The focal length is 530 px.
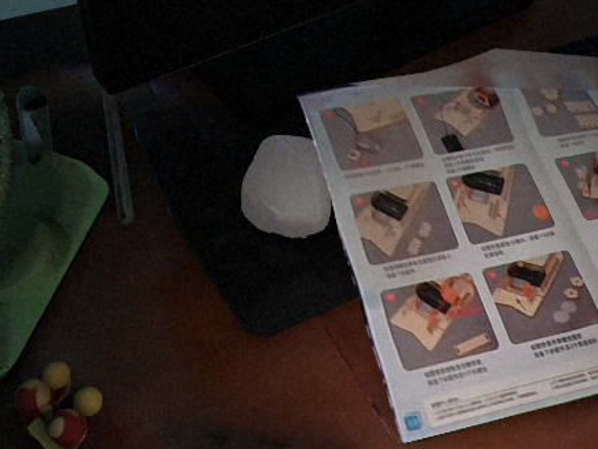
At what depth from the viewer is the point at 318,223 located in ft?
1.037

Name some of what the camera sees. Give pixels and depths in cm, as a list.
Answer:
- thin grey rod (113, 139): 36.4 cm
- small ball cluster ornament (39, 418): 23.1 cm
- instruction sheet (470, 204): 32.8 cm

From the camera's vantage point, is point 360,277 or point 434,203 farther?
point 434,203

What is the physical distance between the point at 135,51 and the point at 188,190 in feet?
0.373

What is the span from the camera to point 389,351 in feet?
0.938

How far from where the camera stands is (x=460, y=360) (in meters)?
0.291

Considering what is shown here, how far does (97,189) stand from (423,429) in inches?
9.47

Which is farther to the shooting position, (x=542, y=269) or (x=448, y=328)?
(x=542, y=269)

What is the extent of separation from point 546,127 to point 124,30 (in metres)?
0.273

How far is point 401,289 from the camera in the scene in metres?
0.299

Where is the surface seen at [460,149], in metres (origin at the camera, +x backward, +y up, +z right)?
(-0.340, 0.047, 0.100)

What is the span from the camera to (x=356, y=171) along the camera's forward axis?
1.049ft

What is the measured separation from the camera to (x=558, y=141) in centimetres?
35.8

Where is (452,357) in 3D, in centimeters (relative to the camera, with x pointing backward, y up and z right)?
(-29.1, -7.1, 8.1)

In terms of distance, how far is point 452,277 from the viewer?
308 mm

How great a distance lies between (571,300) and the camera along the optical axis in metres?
0.312

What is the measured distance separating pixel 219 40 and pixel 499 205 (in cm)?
19.1
